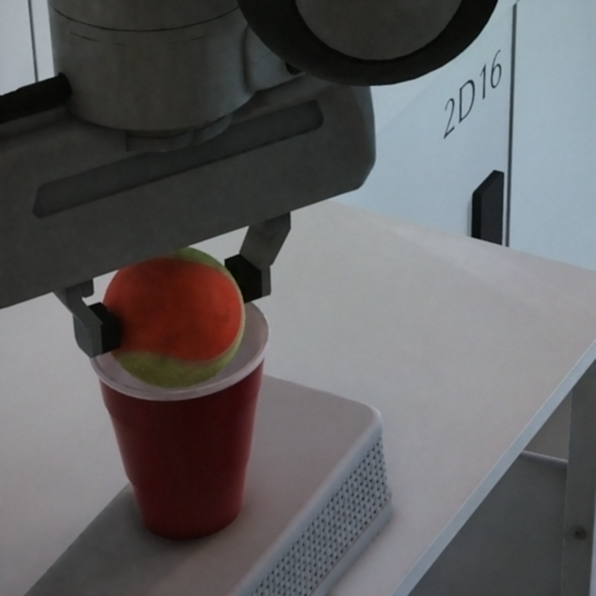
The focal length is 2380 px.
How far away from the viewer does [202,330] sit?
105.9cm

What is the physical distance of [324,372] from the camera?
1.360 m

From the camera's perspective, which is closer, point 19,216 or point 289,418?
point 19,216

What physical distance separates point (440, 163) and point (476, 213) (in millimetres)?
116

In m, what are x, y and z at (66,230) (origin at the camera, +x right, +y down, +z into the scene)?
(-0.098, -0.028, 1.010)

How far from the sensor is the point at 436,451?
1295mm

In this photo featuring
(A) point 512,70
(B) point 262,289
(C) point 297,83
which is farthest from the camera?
(A) point 512,70

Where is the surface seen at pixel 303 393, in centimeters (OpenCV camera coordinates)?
(0.3, 4.9, 123.4)

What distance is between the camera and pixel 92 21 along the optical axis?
965mm

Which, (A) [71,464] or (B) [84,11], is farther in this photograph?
(A) [71,464]

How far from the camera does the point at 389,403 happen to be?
133.4cm

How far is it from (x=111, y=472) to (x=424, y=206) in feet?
3.087

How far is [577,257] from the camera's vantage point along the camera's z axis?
2.598 meters

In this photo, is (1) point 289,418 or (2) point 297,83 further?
(1) point 289,418

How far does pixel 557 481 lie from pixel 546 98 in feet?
3.016

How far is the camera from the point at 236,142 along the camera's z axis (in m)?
1.041

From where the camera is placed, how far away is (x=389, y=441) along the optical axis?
1.303 m

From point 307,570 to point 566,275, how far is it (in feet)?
1.134

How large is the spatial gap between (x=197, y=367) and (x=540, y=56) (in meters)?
1.333

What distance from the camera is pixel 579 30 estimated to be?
2.422 meters

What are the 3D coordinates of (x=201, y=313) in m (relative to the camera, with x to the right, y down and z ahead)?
(-0.043, 0.007, 1.058)

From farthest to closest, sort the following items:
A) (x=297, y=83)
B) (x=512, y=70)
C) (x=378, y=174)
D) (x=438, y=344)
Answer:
1. (x=512, y=70)
2. (x=378, y=174)
3. (x=438, y=344)
4. (x=297, y=83)

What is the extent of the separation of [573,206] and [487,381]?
121.8 centimetres
